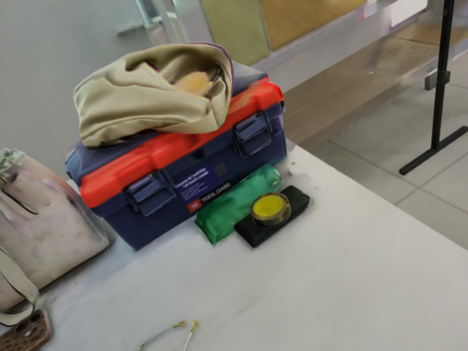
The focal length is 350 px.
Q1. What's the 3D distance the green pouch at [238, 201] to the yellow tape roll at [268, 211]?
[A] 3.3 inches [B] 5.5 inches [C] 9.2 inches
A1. [A] 3.3 inches

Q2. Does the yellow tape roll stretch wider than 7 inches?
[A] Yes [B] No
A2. [B] No

